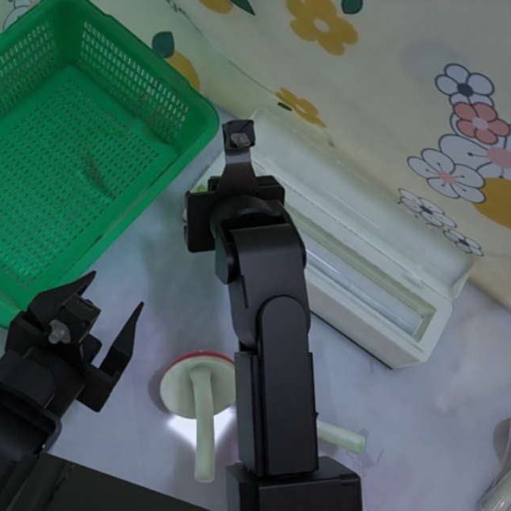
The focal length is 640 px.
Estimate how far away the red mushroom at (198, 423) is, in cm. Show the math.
Physical size ≈ 13.6 cm
Opposite edges: (195, 350), (201, 482)
Size in the image = √((201 − 195)² + (482 − 350)²) = 132 px
Distance from the camera = focal length × physical size ÷ size in the image = 640 × 13.6 ÷ 132 = 65.9 cm
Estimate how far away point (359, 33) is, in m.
0.535
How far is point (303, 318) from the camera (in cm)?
54.3
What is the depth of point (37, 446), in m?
0.485
